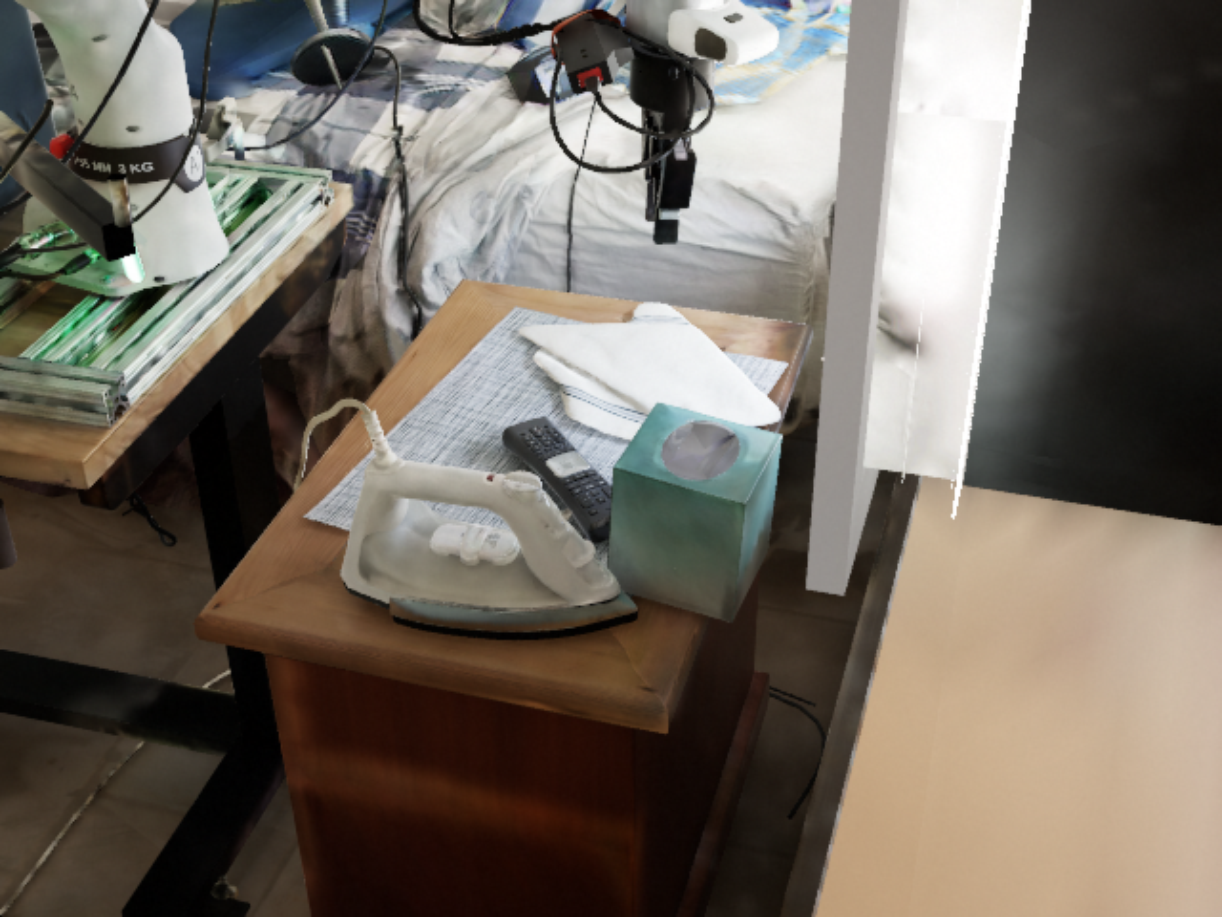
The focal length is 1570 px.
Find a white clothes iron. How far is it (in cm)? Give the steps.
Position in the image: (478, 572)
Endpoints: (357, 506), (637, 616)
Size in the image = √((637 − 357)² + (616 − 506)²) = 301 px
Actual size ≈ 25.4 cm
Depth = focal length × actual size ÷ size in the image = 1570 × 25.4 ÷ 301 = 132.5 cm
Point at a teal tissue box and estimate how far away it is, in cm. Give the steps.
Position in the image: (713, 478)
Endpoints: (664, 603), (715, 416)
Size in the image = √((715 − 664)² + (603 − 416)²) = 194 px
Actual size ≈ 16.7 cm
Depth = focal length × actual size ÷ size in the image = 1570 × 16.7 ÷ 194 = 135.1 cm
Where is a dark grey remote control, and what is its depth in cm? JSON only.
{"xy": [545, 436], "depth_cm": 152.9}
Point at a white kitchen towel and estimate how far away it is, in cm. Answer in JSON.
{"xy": [613, 369], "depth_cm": 166.8}
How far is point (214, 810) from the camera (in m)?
1.849
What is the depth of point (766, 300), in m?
2.030
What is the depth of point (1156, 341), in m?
1.193
